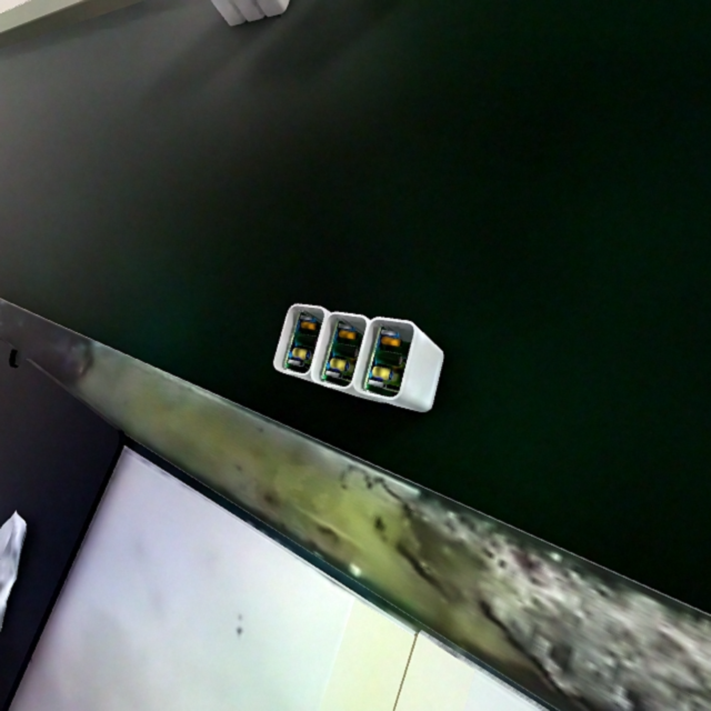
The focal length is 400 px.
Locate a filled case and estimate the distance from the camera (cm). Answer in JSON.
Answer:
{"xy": [398, 368], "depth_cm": 19.1}

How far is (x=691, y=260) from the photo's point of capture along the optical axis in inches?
7.00

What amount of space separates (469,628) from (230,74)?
18.07 inches

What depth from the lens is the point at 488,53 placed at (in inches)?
9.91

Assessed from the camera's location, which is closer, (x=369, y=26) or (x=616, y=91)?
(x=616, y=91)

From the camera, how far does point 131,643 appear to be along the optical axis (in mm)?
242

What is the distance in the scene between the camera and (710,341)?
0.552ft

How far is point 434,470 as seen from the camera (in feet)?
0.676

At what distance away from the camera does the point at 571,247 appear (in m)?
0.202

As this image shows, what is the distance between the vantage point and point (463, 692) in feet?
0.527

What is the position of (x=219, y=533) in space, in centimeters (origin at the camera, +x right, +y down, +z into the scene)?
(-7.9, 10.3, 23.3)

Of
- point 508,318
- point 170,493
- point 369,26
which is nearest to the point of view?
point 508,318

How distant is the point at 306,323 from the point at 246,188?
17.7 cm

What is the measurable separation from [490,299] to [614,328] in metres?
0.058

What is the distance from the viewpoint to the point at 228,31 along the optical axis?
394mm

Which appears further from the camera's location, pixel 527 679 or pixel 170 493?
pixel 170 493

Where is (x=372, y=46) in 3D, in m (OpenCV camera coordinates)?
(0.013, -0.231, 0.299)

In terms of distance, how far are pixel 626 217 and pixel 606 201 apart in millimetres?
13
